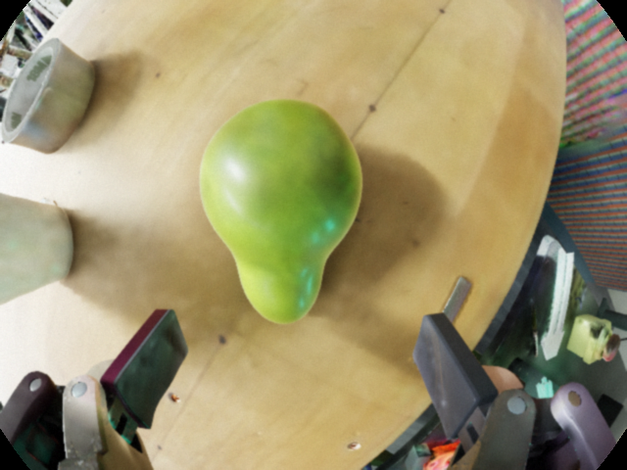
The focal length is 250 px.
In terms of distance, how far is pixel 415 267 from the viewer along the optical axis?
13.3 centimetres

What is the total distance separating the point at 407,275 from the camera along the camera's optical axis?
133mm

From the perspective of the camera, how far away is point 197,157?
0.427ft

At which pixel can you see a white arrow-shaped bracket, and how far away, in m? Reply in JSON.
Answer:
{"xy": [560, 301], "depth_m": 0.228}

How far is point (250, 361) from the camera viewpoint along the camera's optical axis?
133mm

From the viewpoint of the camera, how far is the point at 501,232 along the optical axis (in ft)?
0.435

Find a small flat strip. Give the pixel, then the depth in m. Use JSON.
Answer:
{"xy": [462, 289], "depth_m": 0.130}

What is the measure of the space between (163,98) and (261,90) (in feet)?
0.223

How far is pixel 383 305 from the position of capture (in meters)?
0.133

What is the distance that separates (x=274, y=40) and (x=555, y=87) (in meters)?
0.254

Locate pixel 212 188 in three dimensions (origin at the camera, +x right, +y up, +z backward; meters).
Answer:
(-0.033, 0.015, -0.077)

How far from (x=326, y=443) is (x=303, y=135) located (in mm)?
186

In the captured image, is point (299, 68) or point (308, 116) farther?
point (299, 68)

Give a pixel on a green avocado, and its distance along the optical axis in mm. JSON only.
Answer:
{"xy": [282, 219], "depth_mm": 73}

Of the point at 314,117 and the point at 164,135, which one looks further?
the point at 164,135

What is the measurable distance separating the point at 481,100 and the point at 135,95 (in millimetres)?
240

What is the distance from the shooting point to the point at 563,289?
0.226m

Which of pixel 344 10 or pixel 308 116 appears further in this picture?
pixel 344 10

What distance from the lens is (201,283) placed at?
0.132 meters

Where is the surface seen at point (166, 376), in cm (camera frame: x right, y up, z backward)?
(-4.9, -4.7, -6.5)

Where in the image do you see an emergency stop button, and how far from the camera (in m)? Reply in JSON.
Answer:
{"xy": [586, 324], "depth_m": 0.203}
